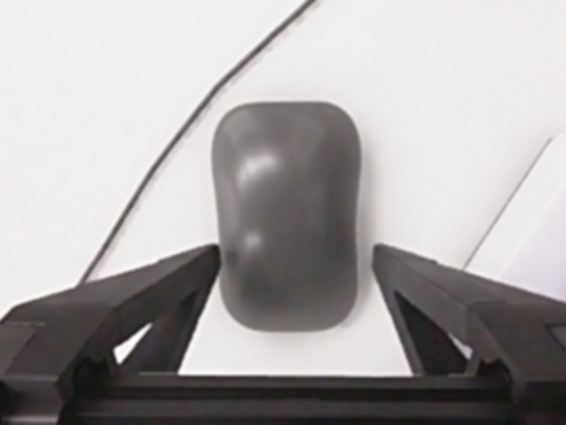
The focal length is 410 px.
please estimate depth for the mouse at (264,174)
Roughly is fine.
about 6 in

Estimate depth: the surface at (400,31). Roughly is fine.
about 7 in

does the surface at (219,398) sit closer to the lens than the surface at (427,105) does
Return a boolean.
true

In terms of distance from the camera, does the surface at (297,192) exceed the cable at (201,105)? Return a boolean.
false

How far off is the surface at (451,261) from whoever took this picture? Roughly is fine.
about 8 in

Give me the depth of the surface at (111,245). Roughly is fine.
about 8 in

